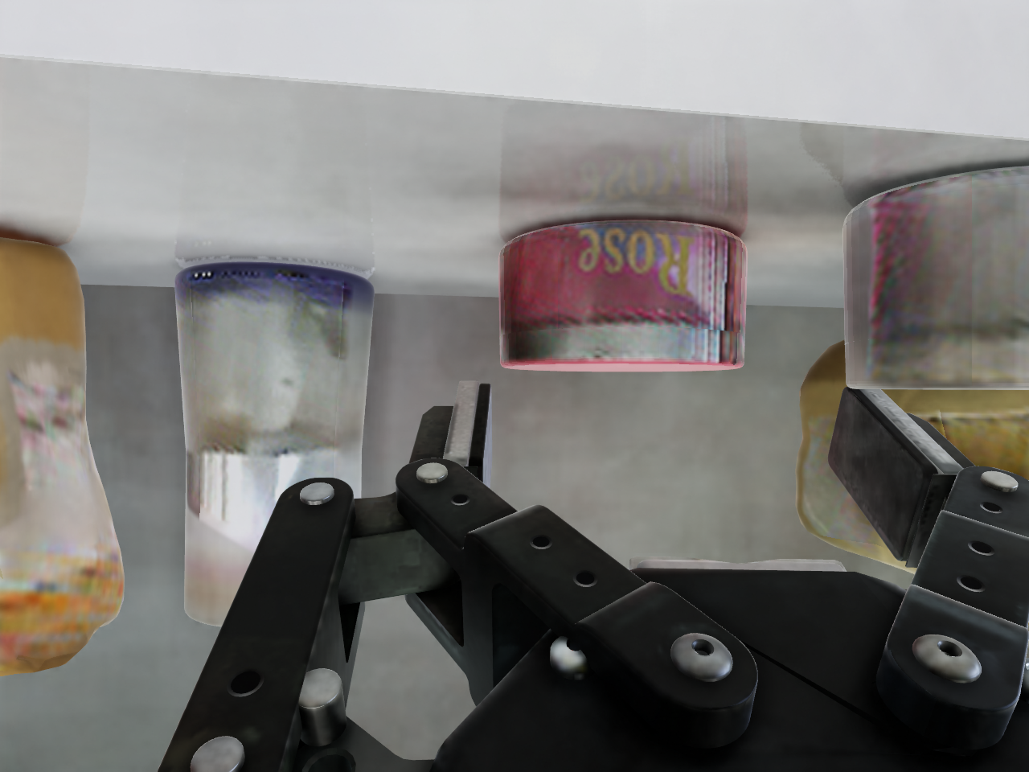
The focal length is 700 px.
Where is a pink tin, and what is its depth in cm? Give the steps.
Pixel: (589, 258)
Edge pixels: (498, 278), (746, 277)
Span in the image = √((746 − 498)² + (278 − 277)²) = 248 px
Physical span ≈ 6.2 cm
Distance = focal length × physical span / span in the image = 700 × 6.2 / 248 = 17.5 cm
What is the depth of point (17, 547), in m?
0.155
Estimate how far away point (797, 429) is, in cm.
32.3
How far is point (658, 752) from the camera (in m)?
0.072
